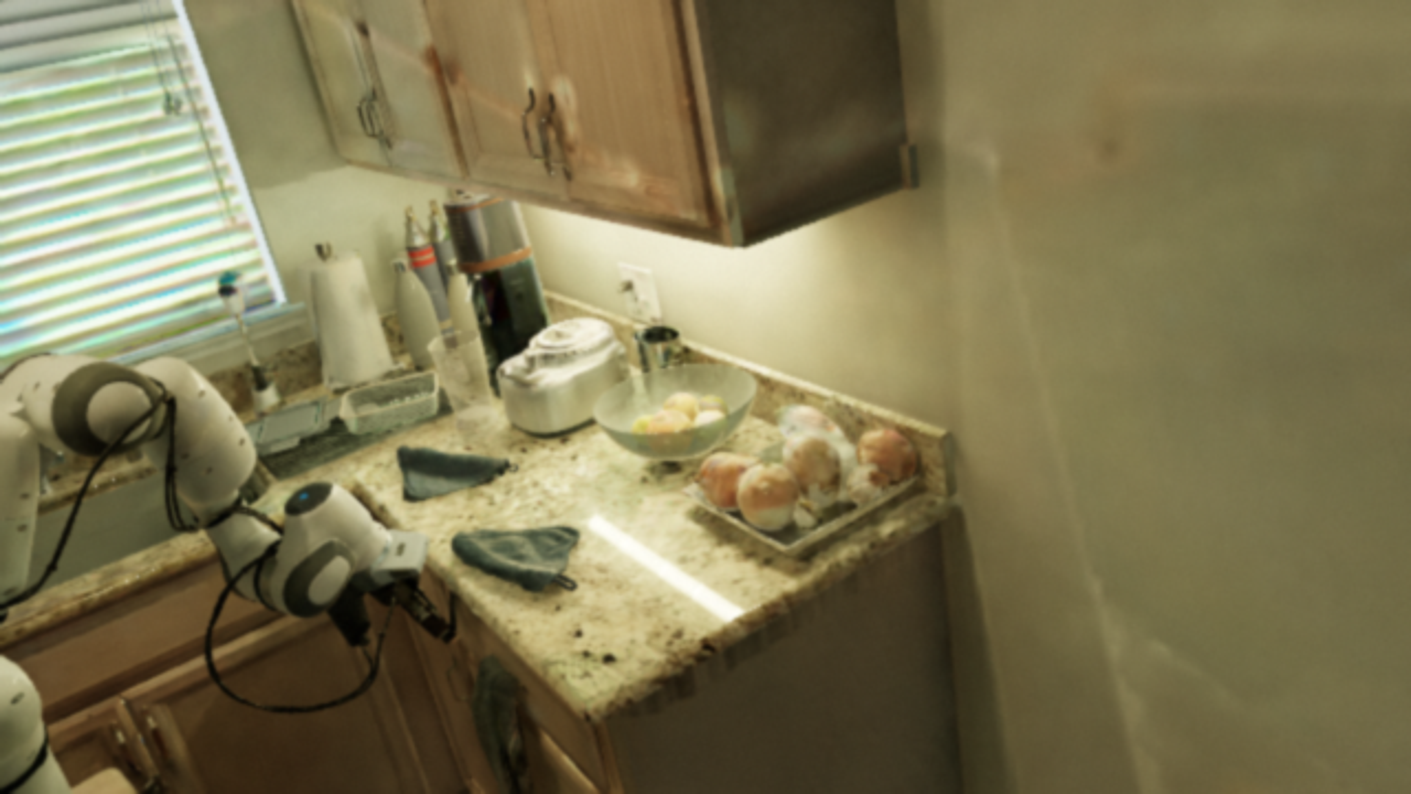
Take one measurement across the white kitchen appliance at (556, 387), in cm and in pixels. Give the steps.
Physical size: about 26.1 cm
Edge pixels: (511, 425), (615, 339)
Apparent size = sqrt((615 - 511)^2 + (425 - 339)^2) = 135 px
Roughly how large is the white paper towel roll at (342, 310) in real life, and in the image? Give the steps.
Physical size: about 28.8 cm
Edge pixels: (330, 260), (360, 381)
Apparent size = sqrt((360 - 330)^2 + (381 - 260)^2) = 125 px
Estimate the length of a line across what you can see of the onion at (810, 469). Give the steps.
Physical size: about 8.1 cm
Edge pixels: (787, 469), (841, 469)
Apparent size = 841 - 787 = 54 px
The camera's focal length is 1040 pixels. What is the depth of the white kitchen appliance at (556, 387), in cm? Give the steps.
Distance from the camera = focal length * physical size / apparent size = 1040 * 26.1 / 135 = 201.1 cm
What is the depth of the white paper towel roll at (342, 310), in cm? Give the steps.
Distance from the camera = focal length * physical size / apparent size = 1040 * 28.8 / 125 = 239.6 cm
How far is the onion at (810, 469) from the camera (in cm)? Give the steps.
Distance from the camera = focal length * physical size / apparent size = 1040 * 8.1 / 54 = 156.0 cm
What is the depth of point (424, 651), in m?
2.117
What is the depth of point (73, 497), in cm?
215.9
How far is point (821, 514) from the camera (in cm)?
150.5
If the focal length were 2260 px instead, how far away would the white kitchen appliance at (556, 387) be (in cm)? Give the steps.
Distance from the camera = focal length * physical size / apparent size = 2260 * 26.1 / 135 = 436.9 cm
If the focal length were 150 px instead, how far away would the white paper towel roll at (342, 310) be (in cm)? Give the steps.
Distance from the camera = focal length * physical size / apparent size = 150 * 28.8 / 125 = 34.6 cm
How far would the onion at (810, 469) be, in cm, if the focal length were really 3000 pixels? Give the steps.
Distance from the camera = focal length * physical size / apparent size = 3000 * 8.1 / 54 = 450.0 cm
